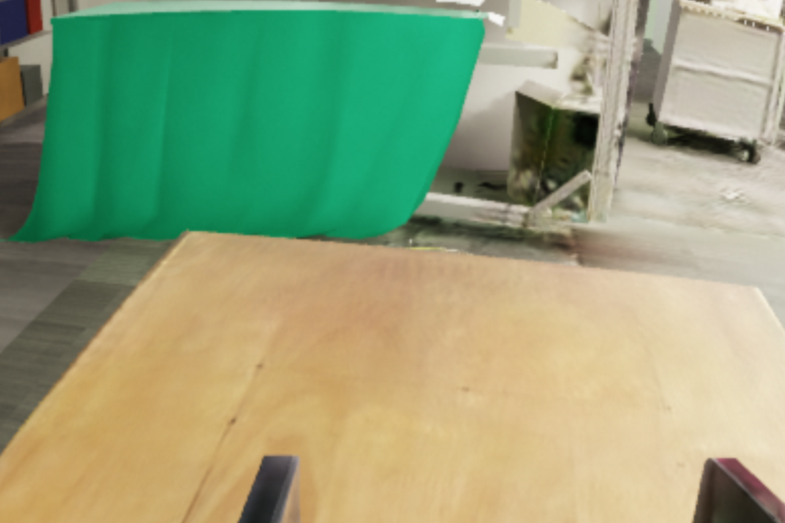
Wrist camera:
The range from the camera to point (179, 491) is 45.3cm.
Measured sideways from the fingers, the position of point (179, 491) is 14.2cm left.
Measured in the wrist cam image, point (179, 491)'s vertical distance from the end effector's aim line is 14.0cm down.
